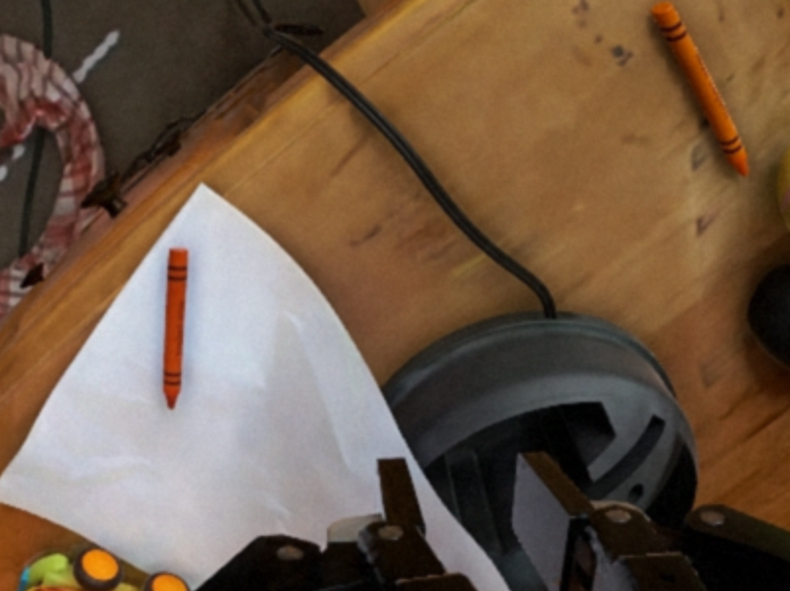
Prompt: How far forward must the end effector still travel before its fingertips draw even with the power cord at 495,253? Answer in a sentence.
Response: To be level with the power cord at 495,253, the gripper must still advance 4.5 in.

Prompt: Need the vertical delta between the gripper's pointing axis and the power cord at 495,253 in gripper coordinates. Answer in a sentence.
Response: Measured in the wrist cam image, the power cord at 495,253's vertical distance from the end effector's aim line is 2.0 in up.

Prompt: Looking at this frame, should the TCP go left to align with the power cord at 495,253? Answer yes or no.
Response: no

